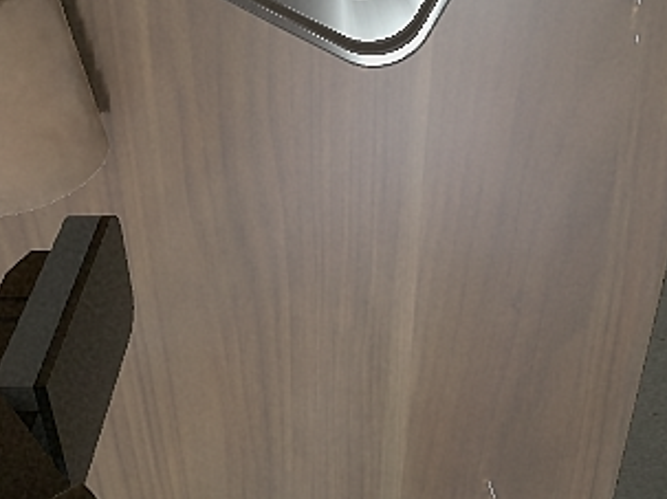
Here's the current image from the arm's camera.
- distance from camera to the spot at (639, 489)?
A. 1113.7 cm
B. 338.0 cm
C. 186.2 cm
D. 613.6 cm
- C
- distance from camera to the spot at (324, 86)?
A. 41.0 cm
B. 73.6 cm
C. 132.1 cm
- A
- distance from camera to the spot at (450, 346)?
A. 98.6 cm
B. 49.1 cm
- B
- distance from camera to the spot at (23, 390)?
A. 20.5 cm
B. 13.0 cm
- B
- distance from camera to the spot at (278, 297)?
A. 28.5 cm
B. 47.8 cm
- B
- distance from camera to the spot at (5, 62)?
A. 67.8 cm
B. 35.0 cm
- B
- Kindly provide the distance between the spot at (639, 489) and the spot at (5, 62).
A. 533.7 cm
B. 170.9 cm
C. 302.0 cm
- B
